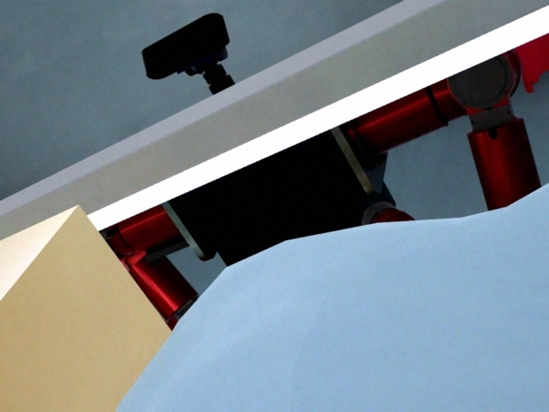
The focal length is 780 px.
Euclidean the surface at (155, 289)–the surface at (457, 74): 74.8 cm
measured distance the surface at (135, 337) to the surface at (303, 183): 85.8 cm
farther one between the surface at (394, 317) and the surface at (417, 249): The surface at (417, 249)
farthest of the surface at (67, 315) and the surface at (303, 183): The surface at (303, 183)
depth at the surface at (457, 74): 115.9 cm
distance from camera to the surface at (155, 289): 156.3 cm
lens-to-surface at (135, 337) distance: 46.1 cm
